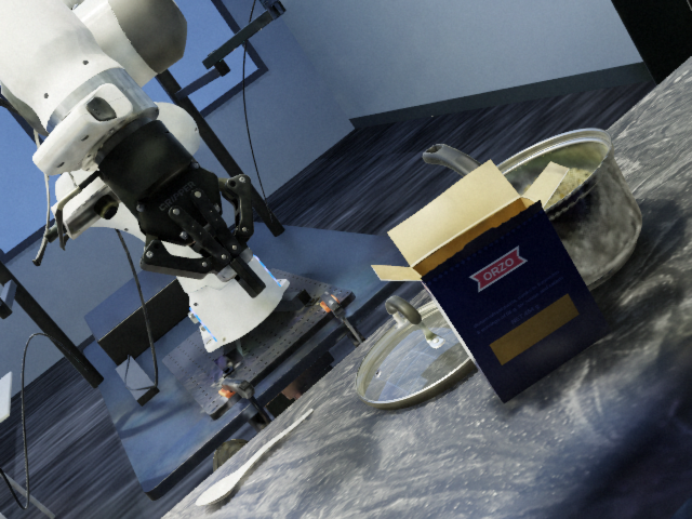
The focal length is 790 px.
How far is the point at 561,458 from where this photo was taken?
55.5 centimetres

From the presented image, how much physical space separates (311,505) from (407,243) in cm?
24.4

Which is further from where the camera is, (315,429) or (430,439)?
(315,429)

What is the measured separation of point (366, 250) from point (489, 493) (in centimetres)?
94.0

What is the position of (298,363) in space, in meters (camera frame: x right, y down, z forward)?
(-0.073, 0.163, 1.238)

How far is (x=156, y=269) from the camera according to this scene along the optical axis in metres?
0.691

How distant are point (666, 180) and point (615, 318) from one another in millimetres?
222

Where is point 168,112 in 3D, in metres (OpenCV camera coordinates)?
(-0.284, -0.234, 1.267)

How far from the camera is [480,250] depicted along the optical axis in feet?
1.992

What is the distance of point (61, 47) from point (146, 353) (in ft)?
4.074

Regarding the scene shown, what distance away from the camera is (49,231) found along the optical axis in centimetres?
73.9

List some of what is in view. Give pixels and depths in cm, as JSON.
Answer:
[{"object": "open food box", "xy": [503, 267], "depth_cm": 61.4}, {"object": "white spoon", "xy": [205, 500], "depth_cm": 80.2}, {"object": "clear pot lid", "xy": [404, 359], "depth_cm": 75.9}]

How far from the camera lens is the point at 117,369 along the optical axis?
1.783 m

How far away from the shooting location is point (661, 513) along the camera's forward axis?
1.531 ft

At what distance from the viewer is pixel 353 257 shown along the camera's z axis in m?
1.498

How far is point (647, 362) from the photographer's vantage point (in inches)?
23.12

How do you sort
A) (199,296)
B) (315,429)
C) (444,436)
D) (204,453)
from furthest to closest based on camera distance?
(199,296) → (204,453) → (315,429) → (444,436)

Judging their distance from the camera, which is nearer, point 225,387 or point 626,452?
point 626,452
